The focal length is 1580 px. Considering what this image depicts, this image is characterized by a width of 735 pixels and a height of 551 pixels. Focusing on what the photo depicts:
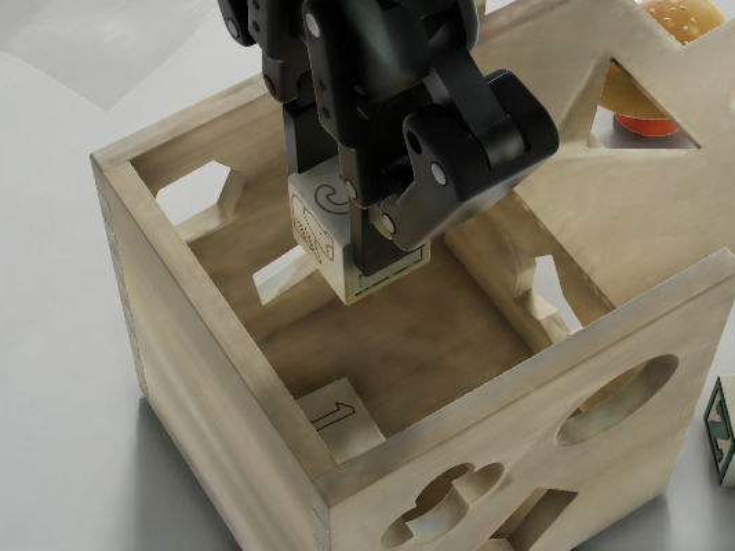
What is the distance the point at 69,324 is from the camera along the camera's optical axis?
609 millimetres

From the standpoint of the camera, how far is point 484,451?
44.2cm

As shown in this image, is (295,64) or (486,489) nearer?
(295,64)

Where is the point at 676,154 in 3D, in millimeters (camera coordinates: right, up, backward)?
(95, 37, -490)

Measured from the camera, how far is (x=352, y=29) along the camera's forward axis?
35.8 centimetres

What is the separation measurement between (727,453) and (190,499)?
19.1 cm

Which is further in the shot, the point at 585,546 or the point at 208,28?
the point at 208,28

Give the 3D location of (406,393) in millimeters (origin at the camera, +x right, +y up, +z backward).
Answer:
(14, -44, -584)

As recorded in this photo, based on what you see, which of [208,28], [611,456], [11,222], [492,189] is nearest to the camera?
[492,189]

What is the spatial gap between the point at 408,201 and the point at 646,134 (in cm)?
31.0

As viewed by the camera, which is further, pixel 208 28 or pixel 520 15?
pixel 208 28

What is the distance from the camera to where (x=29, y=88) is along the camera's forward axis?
678 mm

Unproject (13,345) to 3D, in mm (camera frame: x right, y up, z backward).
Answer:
(-136, -27, -604)

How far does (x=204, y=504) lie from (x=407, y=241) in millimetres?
213

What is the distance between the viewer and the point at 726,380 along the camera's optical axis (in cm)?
56.1

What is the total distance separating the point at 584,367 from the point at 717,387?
0.466 ft

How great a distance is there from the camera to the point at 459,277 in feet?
2.01

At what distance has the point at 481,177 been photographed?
342 millimetres

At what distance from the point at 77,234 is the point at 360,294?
0.689ft

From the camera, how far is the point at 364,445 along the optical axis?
53.8 cm

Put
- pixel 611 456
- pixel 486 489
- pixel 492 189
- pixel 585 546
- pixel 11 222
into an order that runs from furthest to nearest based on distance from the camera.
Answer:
1. pixel 11 222
2. pixel 585 546
3. pixel 611 456
4. pixel 486 489
5. pixel 492 189

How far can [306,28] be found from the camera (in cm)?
36.5

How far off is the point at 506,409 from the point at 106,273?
242 millimetres
